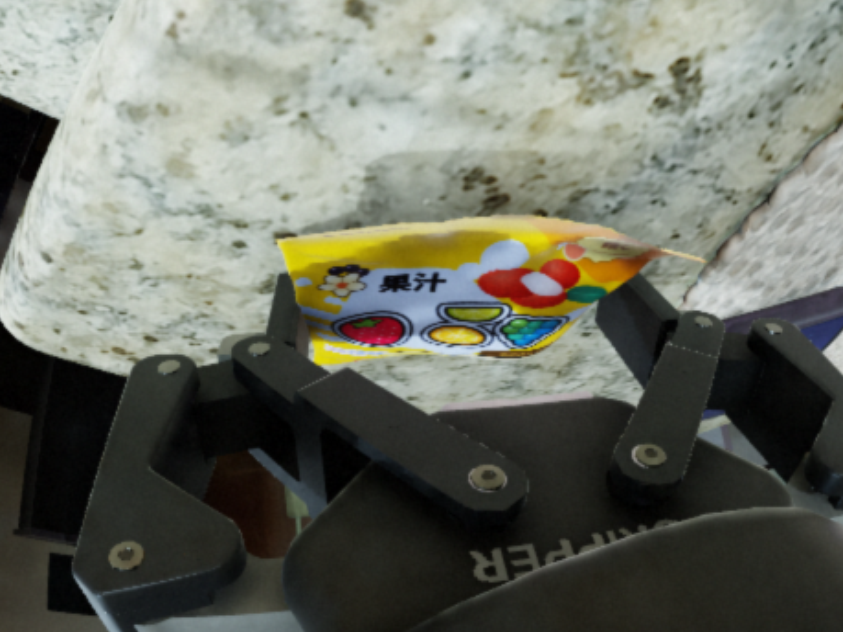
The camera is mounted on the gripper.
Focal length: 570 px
left or right of the jaws: pixel (107, 11)
Answer:
left
In this wrist-cam shot, should you move up or down to point straight at pixel (107, 11)?
Answer:
up
What is the distance between the camera and pixel (107, 11)? Round it.
Answer:
20 centimetres
